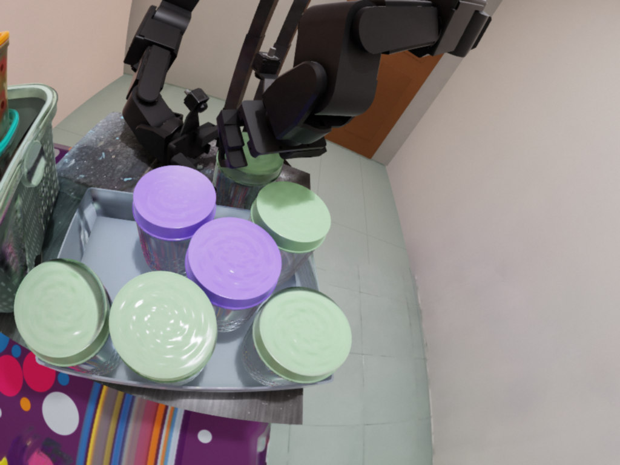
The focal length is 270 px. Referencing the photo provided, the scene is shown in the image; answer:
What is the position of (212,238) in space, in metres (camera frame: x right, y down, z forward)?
(-0.094, 0.006, 0.252)

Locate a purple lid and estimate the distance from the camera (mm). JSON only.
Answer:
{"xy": [230, 247], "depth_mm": 255}

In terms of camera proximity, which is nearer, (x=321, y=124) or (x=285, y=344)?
(x=285, y=344)

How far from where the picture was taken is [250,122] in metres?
0.26

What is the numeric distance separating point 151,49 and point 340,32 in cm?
42.2

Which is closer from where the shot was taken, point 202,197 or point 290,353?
point 290,353

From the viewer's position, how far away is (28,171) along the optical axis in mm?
167

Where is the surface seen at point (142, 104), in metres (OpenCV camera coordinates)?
(-0.280, -0.214, 0.360)

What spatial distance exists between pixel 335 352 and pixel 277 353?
0.185 feet

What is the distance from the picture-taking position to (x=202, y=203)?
272 mm

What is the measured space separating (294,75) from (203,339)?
236mm

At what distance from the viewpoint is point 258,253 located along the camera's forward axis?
26.3cm

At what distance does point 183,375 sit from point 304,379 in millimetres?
105

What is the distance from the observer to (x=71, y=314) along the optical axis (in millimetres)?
152

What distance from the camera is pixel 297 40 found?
0.679 ft

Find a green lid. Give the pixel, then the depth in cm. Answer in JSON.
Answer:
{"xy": [289, 220], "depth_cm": 30.0}

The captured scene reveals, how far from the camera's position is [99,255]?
29.2 centimetres

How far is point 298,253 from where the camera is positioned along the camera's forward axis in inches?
11.88

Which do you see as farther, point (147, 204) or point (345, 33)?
point (147, 204)
